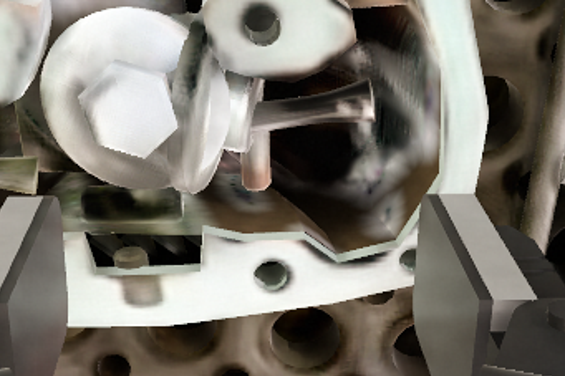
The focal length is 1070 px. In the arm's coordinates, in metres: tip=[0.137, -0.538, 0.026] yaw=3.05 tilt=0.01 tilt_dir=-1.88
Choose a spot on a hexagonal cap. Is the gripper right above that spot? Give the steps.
Hexagonal cap: at (113, 130)
Where the gripper would land: (236, 107)
Offset right in the picture ≈ -0.026 m
Offset up in the picture ≈ -0.002 m
Picture right, in the arm's axes = (cos(yaw), sin(yaw)) = (cos(3.05), sin(3.05)) = (-0.996, 0.091)
Picture up, in the arm's axes = (-sin(yaw), cos(yaw)) = (-0.091, -0.996)
Move = offset right × picture right + offset up × picture up = -0.026 × (-0.996, 0.091) + (-0.002) × (-0.091, -0.996) = (0.026, 0.000) m
Target = tip + move = (0.137, -0.538) + (0.026, 0.000) = (0.163, -0.538) m
Length of the move = √(0.026² + 0.000²) = 0.026 m
Lined up (within 0.02 m)? 0.026 ≥ 0.02, so no
